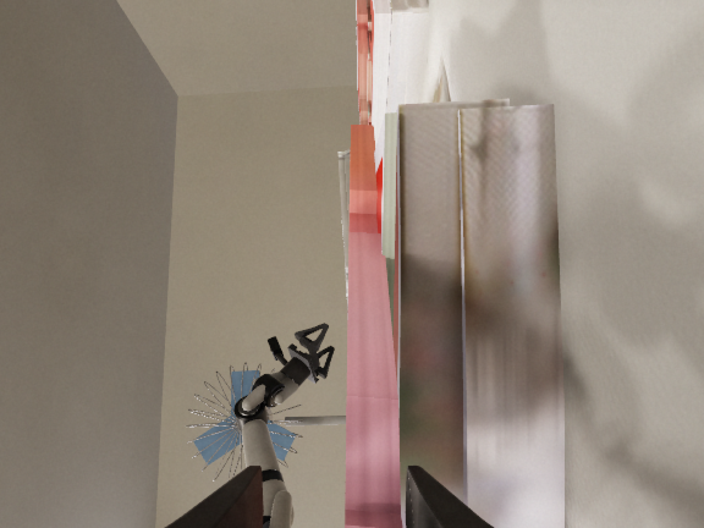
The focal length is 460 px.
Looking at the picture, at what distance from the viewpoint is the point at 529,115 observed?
14.9 cm

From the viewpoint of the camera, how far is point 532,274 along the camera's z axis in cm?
15.1

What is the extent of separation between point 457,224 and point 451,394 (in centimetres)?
5.8

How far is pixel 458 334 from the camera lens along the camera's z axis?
156mm

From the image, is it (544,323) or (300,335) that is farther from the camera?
(300,335)

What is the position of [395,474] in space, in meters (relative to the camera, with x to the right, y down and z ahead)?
(0.010, 0.046, 0.101)

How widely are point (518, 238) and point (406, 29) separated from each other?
0.27 metres

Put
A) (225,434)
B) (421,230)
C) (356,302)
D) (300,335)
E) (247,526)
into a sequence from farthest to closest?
(225,434), (300,335), (421,230), (356,302), (247,526)

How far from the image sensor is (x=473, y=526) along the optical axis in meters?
0.07

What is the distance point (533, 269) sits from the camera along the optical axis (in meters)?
0.15

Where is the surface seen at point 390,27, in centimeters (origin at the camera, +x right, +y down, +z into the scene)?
(3.0, -18.2, 35.3)

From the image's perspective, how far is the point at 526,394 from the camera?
0.15 meters

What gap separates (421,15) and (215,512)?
0.36 m

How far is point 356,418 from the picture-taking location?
0.10 m

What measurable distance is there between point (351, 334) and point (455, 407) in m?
0.06

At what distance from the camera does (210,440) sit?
1.59 m

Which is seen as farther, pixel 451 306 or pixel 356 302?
pixel 451 306

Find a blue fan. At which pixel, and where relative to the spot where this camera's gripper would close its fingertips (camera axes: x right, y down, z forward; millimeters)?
(227, 436), offset (-429, 553, 1492)
